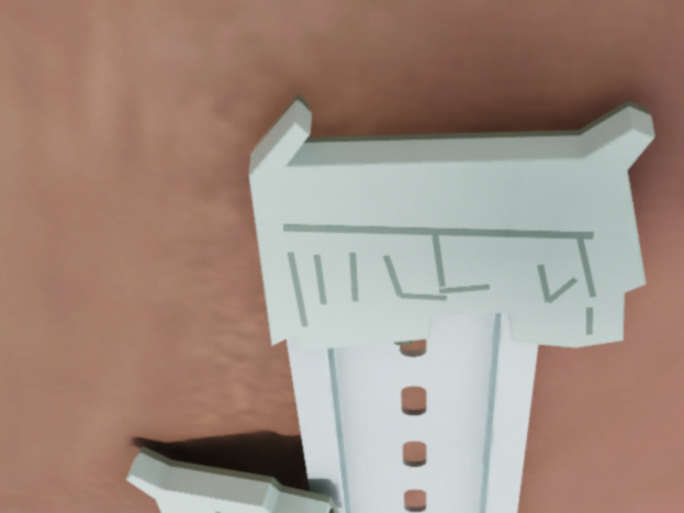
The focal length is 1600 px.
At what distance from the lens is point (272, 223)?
192mm

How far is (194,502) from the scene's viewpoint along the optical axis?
0.27 m

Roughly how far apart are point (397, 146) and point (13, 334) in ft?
0.26

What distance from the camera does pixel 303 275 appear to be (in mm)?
197

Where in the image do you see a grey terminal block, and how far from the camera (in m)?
(317, 218), 0.191 m

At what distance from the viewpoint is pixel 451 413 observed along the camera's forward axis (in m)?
0.26

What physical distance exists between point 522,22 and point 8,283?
0.290 ft

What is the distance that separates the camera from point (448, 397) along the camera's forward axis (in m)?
0.25

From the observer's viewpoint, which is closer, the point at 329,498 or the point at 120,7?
the point at 120,7

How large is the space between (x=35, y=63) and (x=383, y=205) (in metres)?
0.04

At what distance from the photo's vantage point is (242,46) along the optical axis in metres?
0.18

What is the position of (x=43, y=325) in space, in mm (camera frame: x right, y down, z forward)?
(-44, 10, 236)

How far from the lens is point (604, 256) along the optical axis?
0.19 m

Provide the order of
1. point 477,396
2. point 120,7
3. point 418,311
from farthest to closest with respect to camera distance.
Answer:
point 477,396 → point 418,311 → point 120,7

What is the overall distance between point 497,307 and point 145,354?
0.07 meters

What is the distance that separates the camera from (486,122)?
0.628ft

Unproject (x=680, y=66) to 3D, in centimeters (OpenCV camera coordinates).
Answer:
(3.8, -2.2, 18.1)
